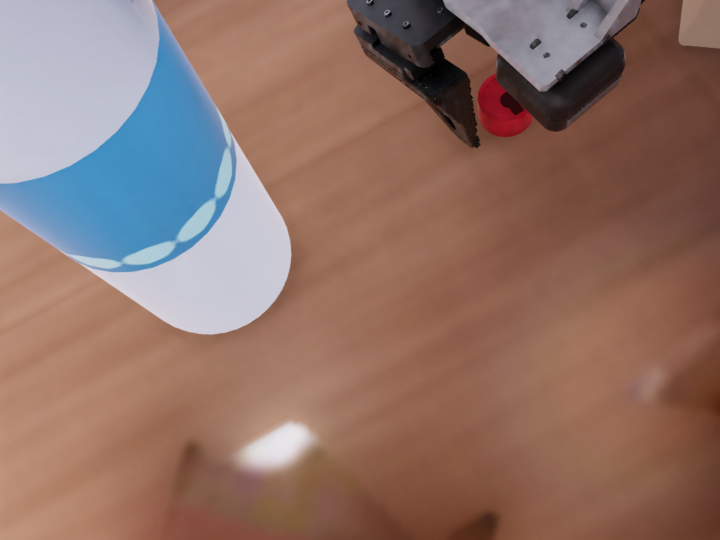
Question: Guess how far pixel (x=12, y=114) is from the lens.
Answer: It's about 21.8cm away.

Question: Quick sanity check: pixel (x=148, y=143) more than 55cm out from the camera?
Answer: Nope.

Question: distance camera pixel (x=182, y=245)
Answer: Its depth is about 32.4cm.

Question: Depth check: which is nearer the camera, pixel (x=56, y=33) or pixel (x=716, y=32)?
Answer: Pixel (x=56, y=33) is the nearer one.

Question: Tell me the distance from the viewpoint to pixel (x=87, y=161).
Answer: I'd say 24.8cm.

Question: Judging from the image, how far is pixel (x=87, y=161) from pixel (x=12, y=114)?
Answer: I get 3.3cm.

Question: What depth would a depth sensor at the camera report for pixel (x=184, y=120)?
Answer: Pixel (x=184, y=120) sits about 28.0cm away.

